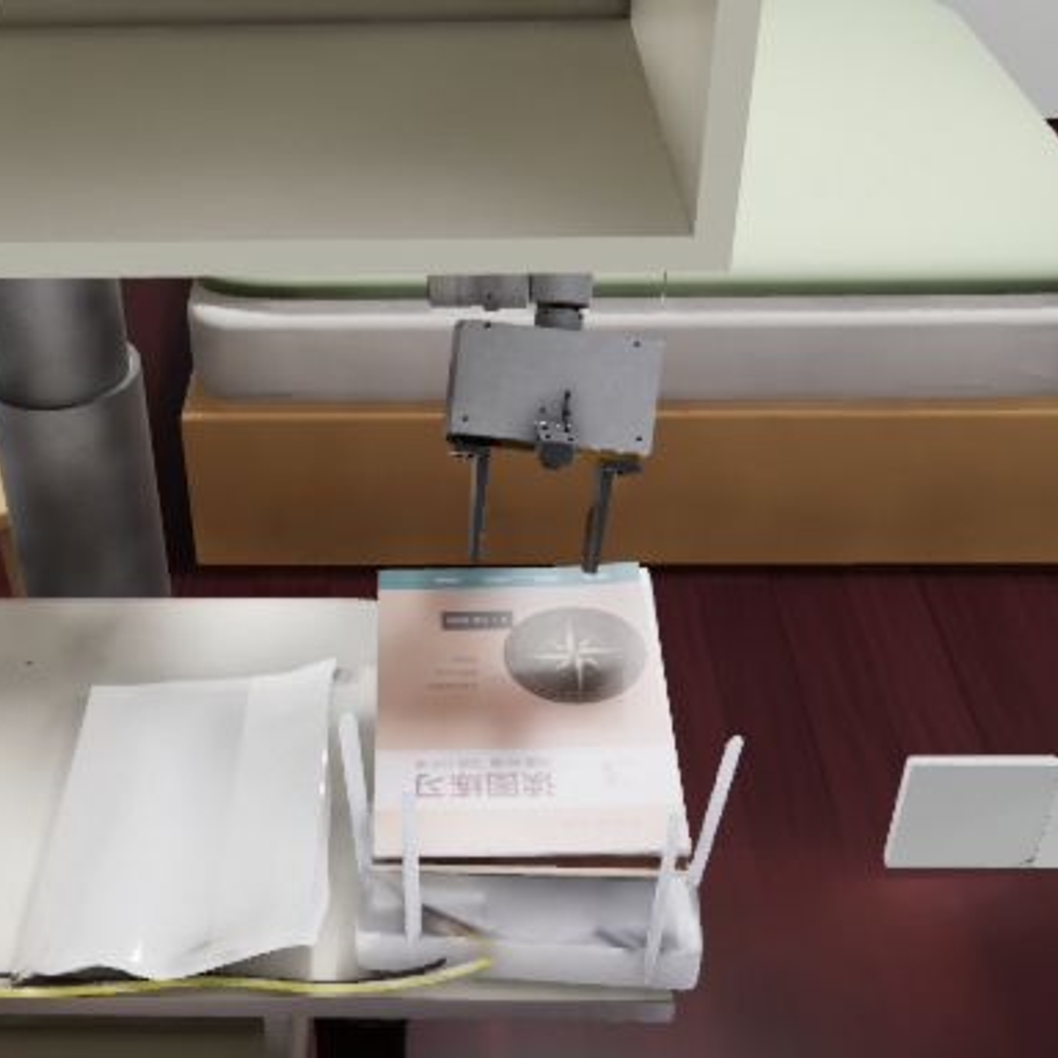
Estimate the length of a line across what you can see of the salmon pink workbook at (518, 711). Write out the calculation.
Real span ≈ 20.7 cm
Edge pixels: (378, 715), (663, 707)
Span in pixels = √((663 - 378)² + (715 - 707)²) = 285 px
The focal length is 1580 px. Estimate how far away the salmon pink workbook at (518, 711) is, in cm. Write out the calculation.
Distance = focal length · real span / span in pixels = 1580 · 20.7 / 285 = 114.8 cm
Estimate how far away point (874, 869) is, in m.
2.11
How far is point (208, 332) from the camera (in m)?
2.44
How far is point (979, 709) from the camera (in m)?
2.35
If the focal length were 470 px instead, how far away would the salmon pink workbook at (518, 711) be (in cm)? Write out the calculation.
Distance = focal length · real span / span in pixels = 470 · 20.7 / 285 = 34.1 cm
